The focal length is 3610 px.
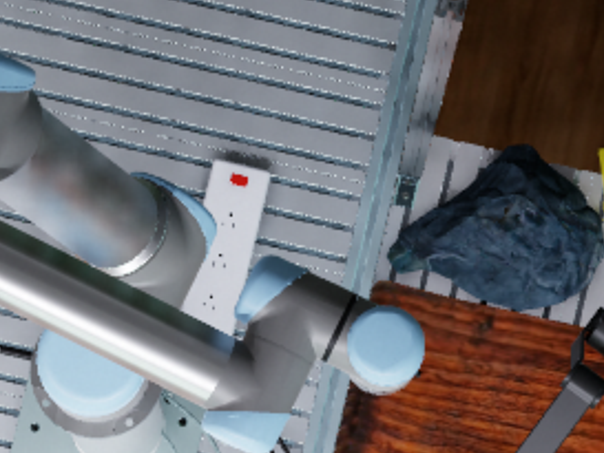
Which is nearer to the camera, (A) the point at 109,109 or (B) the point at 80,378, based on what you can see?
(B) the point at 80,378

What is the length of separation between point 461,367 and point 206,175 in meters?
0.404

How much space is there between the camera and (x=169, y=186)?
383.5 cm

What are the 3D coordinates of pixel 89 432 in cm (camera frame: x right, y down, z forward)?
(-23.1, 22.4, 392.4)

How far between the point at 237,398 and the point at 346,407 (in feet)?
3.406

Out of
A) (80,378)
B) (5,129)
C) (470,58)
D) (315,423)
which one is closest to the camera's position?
(5,129)

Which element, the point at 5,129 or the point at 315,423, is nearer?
the point at 5,129

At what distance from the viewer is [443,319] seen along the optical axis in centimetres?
457.1

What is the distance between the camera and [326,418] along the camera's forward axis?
14.732 ft

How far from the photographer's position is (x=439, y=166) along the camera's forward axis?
4606 mm

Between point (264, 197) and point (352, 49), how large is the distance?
0.737ft

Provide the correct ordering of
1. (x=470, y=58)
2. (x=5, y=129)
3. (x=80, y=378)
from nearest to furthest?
(x=5, y=129)
(x=80, y=378)
(x=470, y=58)

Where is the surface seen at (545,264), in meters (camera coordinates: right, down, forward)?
(0.307, 0.047, 4.547)

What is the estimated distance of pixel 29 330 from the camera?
4.503 m

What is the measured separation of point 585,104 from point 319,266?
964 mm

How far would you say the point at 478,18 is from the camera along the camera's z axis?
212.03 inches

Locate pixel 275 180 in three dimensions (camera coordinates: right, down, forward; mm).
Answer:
(-33, -59, 4542)

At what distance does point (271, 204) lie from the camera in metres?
4.533

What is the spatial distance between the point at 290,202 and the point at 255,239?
6.8 centimetres

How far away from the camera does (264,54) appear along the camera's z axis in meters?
4.563

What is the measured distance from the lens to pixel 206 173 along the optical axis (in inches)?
178.65

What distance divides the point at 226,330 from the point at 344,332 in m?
0.961

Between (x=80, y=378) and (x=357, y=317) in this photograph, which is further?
(x=80, y=378)
